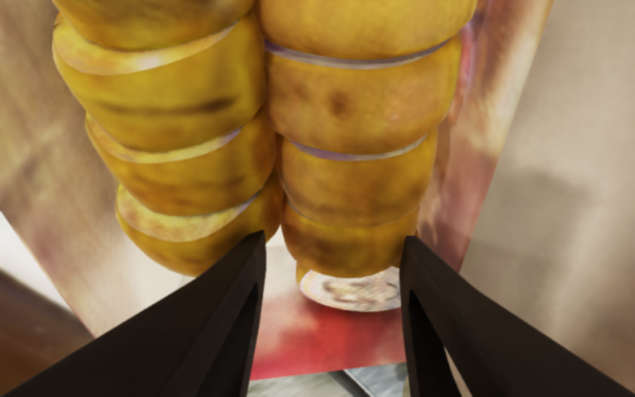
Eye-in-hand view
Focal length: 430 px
<question>Which is the more faraway one, the golden sushi slice at (197, 93) or pixel (457, 153)?</question>
<answer>pixel (457, 153)</answer>
<question>Find how much deeper pixel (497, 241) is than pixel (159, 341) in this image. I need it in centimetres. Leave out the unit.</question>
<answer>4.6</answer>
<question>Along the viewing direction, how far away is pixel (552, 45)? I need it in centimetres. Leave out the unit.</question>
<answer>7.7</answer>
<question>How far would I have to move to get from the golden sushi slice at (197, 93) to pixel (552, 45) in a straight line? I need it in centimetres. Leave out the unit.</question>
<answer>6.5</answer>
<question>Guess how far pixel (216, 83) is from the lens. I need it in centimetres. Leave out the unit.</question>
<answer>7.9</answer>
<question>Checking: how far is pixel (494, 45) from my camera right now? I need it in centimetres. Leave out the unit.</question>
<answer>9.0</answer>
<question>Straight-line distance, pixel (497, 241) to pixel (64, 253)? I need it in centimetres. Leave out the unit.</question>
<answer>10.8</answer>
<question>Find the depth of pixel (64, 253). I need it in centimetres. Leave out the unit.</question>
<answer>10.6</answer>
